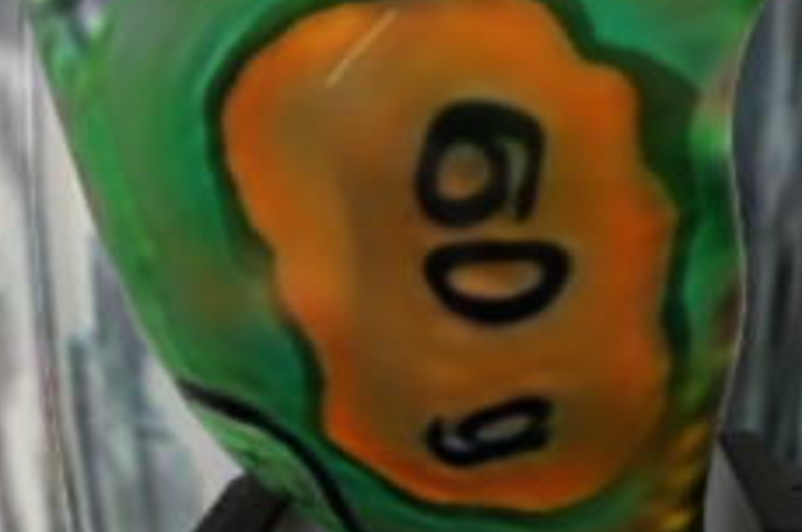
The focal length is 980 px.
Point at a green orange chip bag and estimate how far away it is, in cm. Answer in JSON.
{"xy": [499, 201], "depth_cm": 10.3}
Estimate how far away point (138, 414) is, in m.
0.18
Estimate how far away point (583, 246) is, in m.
0.11
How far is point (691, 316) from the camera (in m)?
0.11
